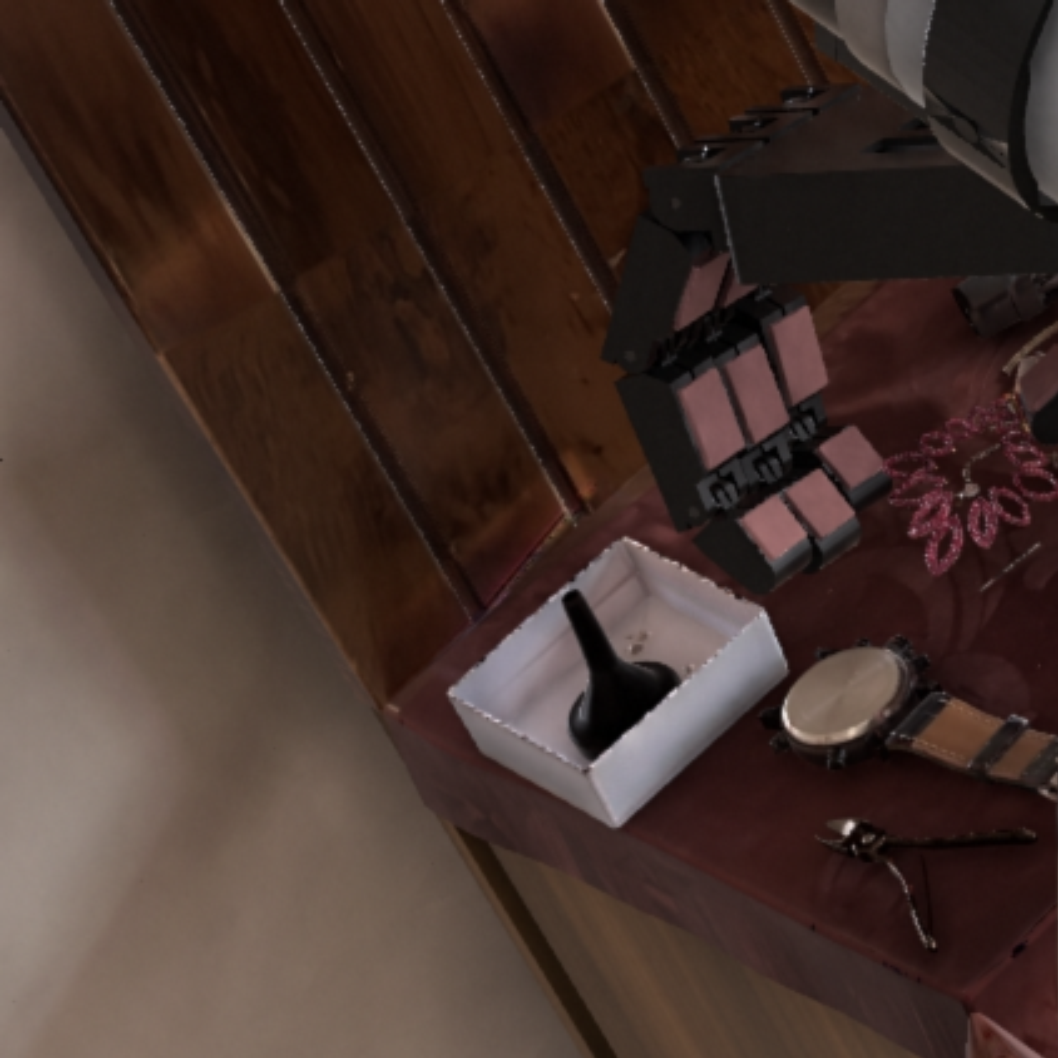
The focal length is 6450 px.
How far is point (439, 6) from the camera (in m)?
2.236
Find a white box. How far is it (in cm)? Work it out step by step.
Position in the image: (653, 597)
Endpoints: (516, 773), (723, 586)
Size in the image = √((723 − 516)² + (773 − 586)²) = 279 px
Actual size ≈ 9.7 cm
Depth = focal length × actual size ÷ size in the image = 6450 × 9.7 ÷ 279 = 224.2 cm
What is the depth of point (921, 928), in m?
2.098
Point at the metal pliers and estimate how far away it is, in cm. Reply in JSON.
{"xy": [856, 843], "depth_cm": 214.3}
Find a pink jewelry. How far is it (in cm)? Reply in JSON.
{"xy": [936, 567], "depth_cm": 221.2}
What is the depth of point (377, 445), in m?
2.279
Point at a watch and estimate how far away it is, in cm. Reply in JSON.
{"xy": [823, 708], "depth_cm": 218.7}
